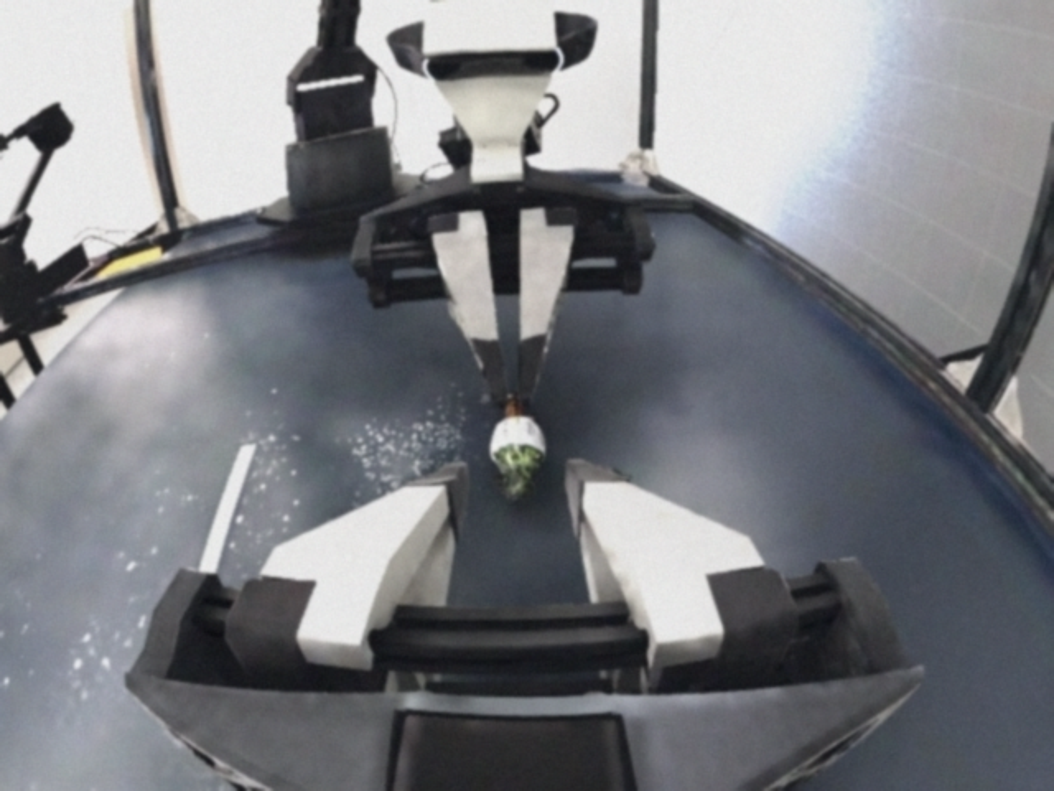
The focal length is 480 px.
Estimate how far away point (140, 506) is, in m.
0.186
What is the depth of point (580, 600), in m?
0.158
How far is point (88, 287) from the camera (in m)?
0.443
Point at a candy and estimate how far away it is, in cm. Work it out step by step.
Pixel: (531, 444)
Edges: (490, 445), (545, 445)
Size in the image = 545 − 490 = 55 px
Physical size ≈ 2.1 cm
Distance = focal length × physical size ÷ size in the image = 480 × 2.1 ÷ 55 = 18.3 cm
